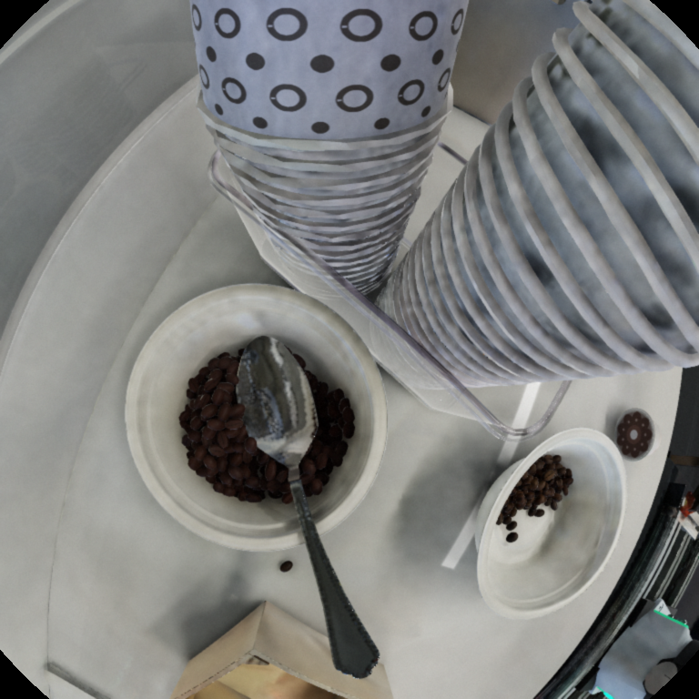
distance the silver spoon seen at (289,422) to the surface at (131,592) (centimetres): 23.2
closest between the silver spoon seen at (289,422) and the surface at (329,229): surface at (329,229)
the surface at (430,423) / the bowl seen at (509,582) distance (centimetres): 15.6
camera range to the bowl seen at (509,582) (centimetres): 18.5
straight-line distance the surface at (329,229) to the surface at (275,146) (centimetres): 5.1
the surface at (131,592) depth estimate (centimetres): 17.6
